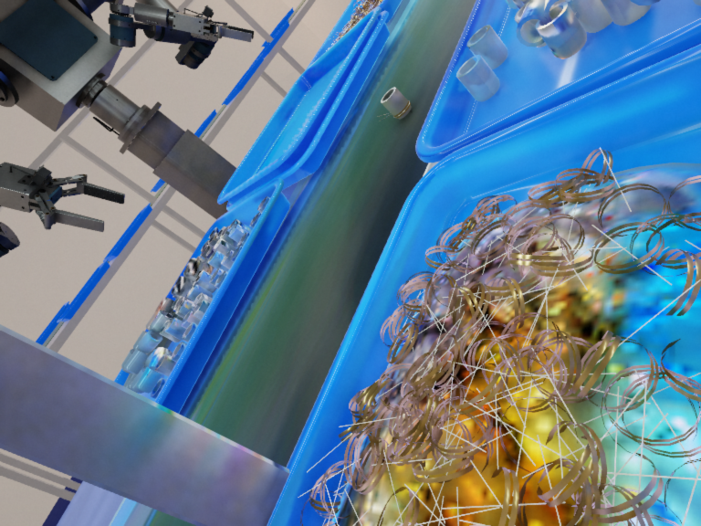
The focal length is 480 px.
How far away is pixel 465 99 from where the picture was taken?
0.426 meters

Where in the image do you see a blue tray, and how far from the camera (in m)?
[368,53], 0.801 m

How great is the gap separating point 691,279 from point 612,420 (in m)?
0.053

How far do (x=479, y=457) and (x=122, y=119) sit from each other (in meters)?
1.515

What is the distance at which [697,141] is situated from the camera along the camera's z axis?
0.227 metres

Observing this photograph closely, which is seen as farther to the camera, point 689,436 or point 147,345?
point 147,345

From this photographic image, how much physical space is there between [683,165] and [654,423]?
0.132 meters

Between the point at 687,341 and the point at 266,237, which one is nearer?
the point at 687,341

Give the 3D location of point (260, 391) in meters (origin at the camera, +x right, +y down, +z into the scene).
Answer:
(-0.084, 0.120, 0.444)

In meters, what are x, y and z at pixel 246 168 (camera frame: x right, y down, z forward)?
(-0.205, -0.187, 0.942)

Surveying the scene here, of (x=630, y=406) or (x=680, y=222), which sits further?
(x=680, y=222)

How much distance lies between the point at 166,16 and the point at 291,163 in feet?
2.969

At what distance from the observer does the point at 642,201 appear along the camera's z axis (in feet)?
0.682

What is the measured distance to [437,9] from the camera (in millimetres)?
759

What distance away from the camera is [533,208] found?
25.9cm

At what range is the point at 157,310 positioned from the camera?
2.563ft

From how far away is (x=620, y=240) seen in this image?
196mm

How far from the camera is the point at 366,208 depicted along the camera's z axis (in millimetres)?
509
